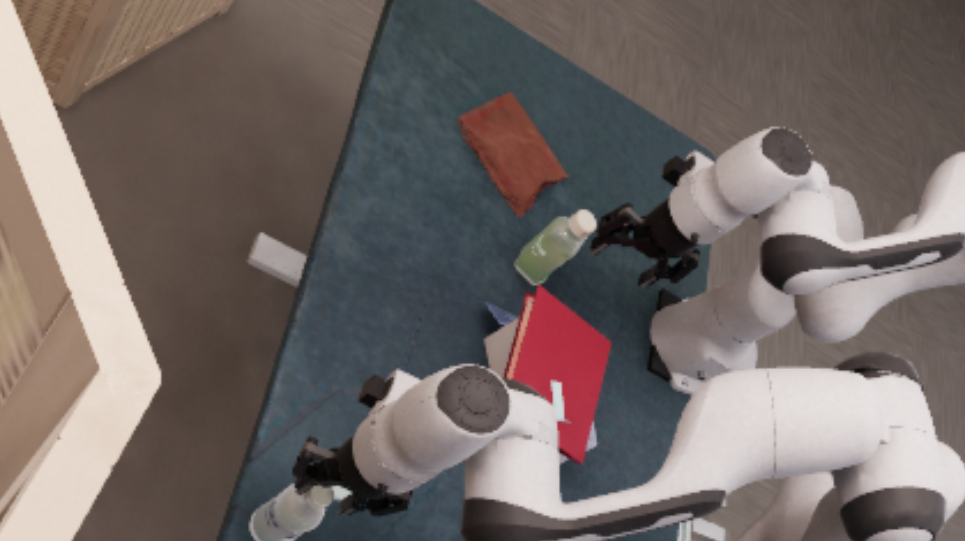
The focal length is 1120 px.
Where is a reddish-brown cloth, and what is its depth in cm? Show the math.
Pixel: (517, 169)
Opposite edges: (480, 106), (540, 193)
Apparent size = √((540 − 480)² + (193 − 106)²) = 106 px
Actual size ≈ 17.3 cm
Distance = focal length × actual size / apparent size = 1120 × 17.3 / 106 = 182.8 cm
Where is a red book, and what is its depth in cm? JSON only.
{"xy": [546, 337], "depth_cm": 161.3}
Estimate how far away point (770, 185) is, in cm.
136.4
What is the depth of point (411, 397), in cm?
106.2
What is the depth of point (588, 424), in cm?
162.8
